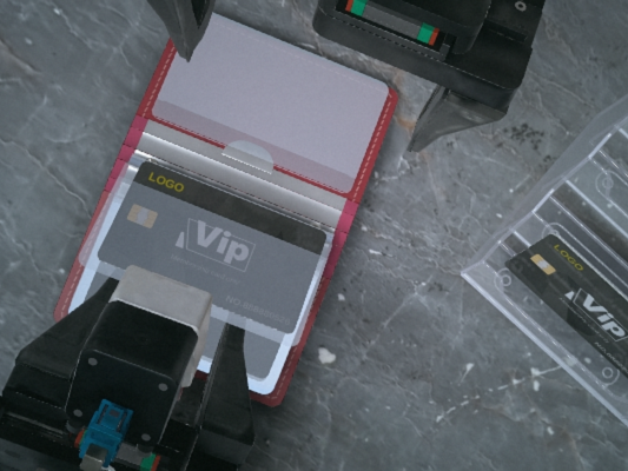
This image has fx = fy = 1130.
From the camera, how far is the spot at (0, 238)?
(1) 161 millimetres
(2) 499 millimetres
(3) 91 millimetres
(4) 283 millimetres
(2)
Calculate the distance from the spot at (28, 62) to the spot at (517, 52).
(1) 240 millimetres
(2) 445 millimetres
(1)
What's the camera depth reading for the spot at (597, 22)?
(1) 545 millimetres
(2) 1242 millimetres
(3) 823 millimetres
(1)
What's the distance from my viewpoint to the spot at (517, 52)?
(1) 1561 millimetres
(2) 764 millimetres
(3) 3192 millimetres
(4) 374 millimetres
(4)
